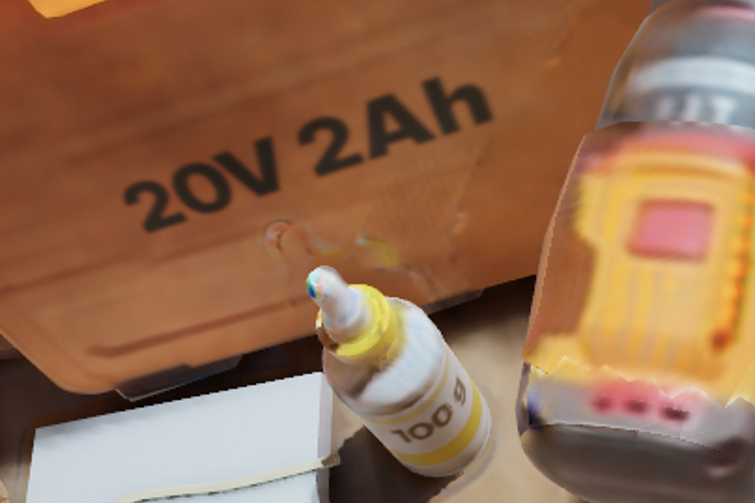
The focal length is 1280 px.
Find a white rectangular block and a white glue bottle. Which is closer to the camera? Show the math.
White rectangular block: at (199, 440), depth ≈ 55.1 cm
White glue bottle: at (412, 369), depth ≈ 44.8 cm
Comparison: 44.8 < 55.1
Answer: white glue bottle
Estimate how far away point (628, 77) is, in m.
0.312
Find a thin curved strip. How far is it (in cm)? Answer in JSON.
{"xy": [268, 479], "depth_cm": 52.5}
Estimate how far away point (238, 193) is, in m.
0.464
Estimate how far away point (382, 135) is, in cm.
44.7
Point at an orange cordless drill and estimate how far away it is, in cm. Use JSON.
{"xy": [729, 434], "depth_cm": 26.1}
